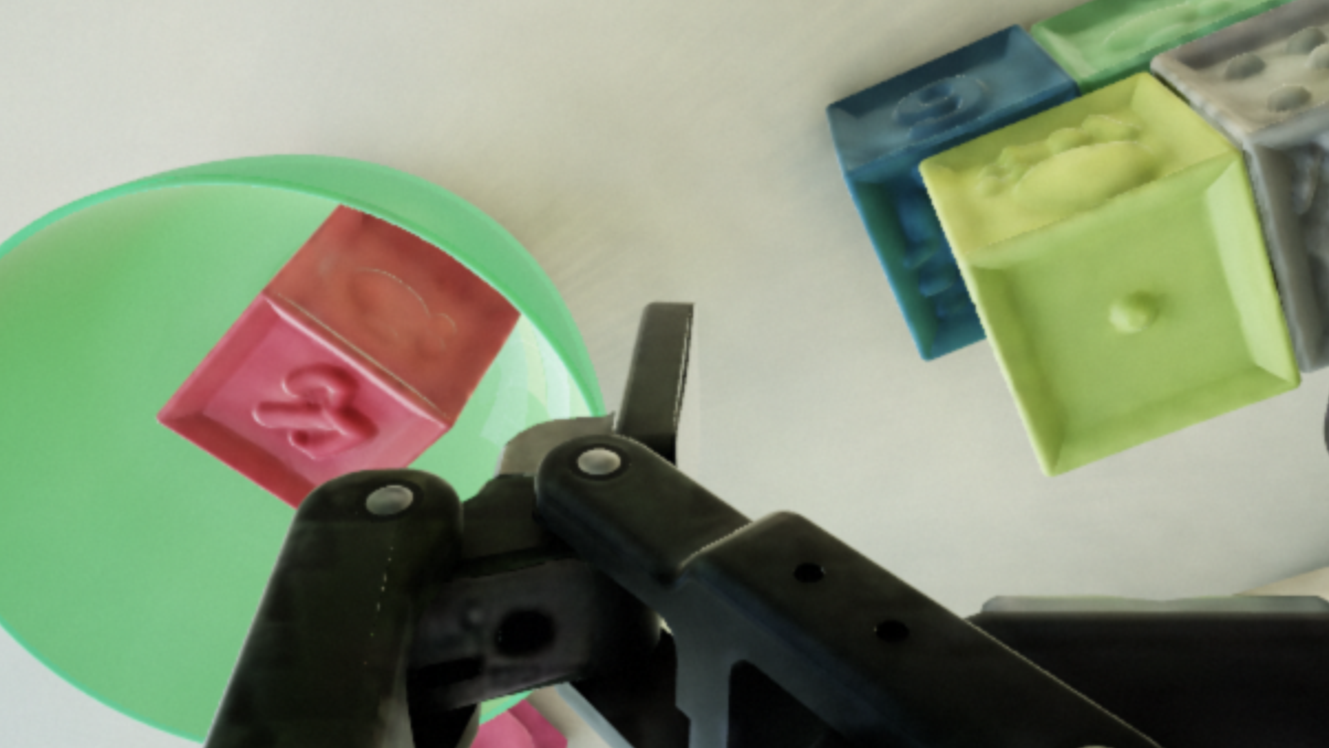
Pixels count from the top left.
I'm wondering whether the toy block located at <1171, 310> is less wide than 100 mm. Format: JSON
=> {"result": true}
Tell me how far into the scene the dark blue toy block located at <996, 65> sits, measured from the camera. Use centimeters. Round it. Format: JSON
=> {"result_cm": 31}
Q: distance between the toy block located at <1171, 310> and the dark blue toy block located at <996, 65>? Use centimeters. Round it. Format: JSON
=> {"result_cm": 10}
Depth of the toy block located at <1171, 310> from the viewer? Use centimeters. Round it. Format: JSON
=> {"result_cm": 24}
